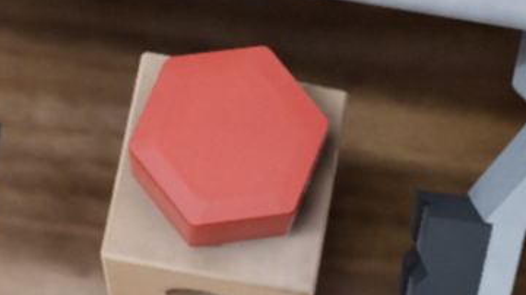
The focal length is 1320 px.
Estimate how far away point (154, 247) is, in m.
0.18
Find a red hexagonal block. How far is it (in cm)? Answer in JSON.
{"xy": [218, 145], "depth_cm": 16.8}
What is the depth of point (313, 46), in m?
0.25
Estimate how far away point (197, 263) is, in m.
0.18
